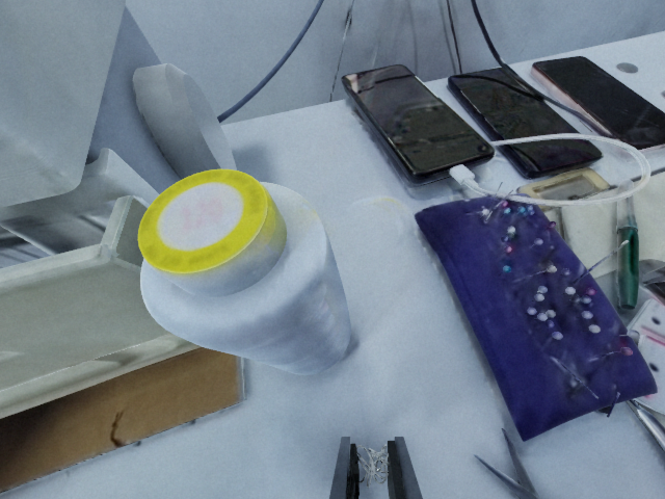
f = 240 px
Need the left-right offset of the purple pin cushion at <530, 277> wrt the fingertips. Answer in inches. Digits only. Positive means right. -> 3.3
What translation, sideways and vertical only, points the jaws at the black phone at <434, 138> (inches)? Digits only. Use signs: + is right and up. -> [2.3, 7.5]
In image terms, is the phone at <624, 119> left of the end effector? Answer yes or no. -> no
How far past the fingertips, in the pointing direction, is the phone at <624, 119> (inches)? Digits only. -> 5.1
Determine if the end effector, advanced 3 inches along its pointing direction, would still be short of the black phone at <434, 138>. Answer yes or no. -> yes
What's the along-axis gap between the gripper tips and the purple pin cushion at <530, 277> (inches)? Digits only. -> 1.0
